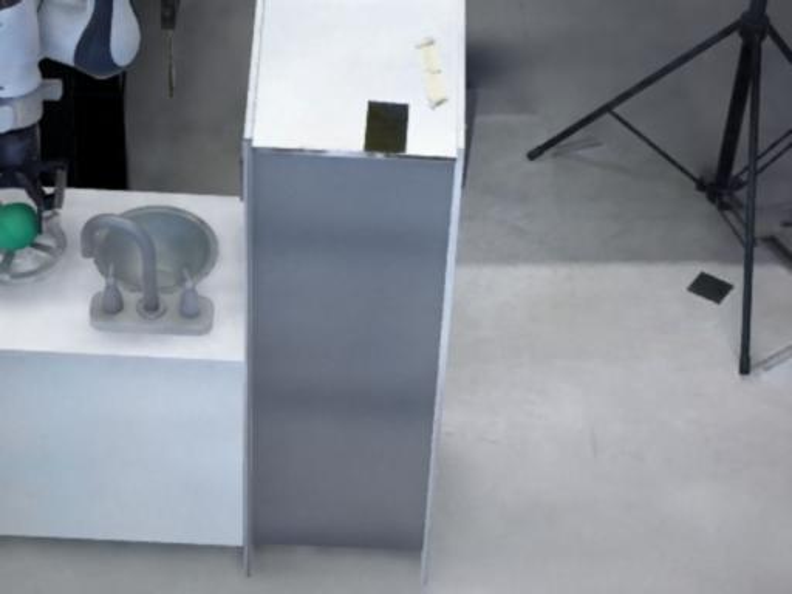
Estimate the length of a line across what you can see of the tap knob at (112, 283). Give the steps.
Real size ≈ 6.3 cm
Opposite edges: (112, 264), (112, 314)
Size in the image = 314 − 264 = 50 px
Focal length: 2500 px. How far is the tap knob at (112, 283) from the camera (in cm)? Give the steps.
Distance from the camera = focal length × real size ÷ size in the image = 2500 × 6.3 ÷ 50 = 315.0 cm
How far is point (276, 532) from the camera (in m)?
3.443
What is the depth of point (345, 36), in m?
3.040
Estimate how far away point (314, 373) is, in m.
3.208
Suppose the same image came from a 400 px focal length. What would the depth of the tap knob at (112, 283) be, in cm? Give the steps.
Distance from the camera = focal length × real size ÷ size in the image = 400 × 6.3 ÷ 50 = 50.4 cm
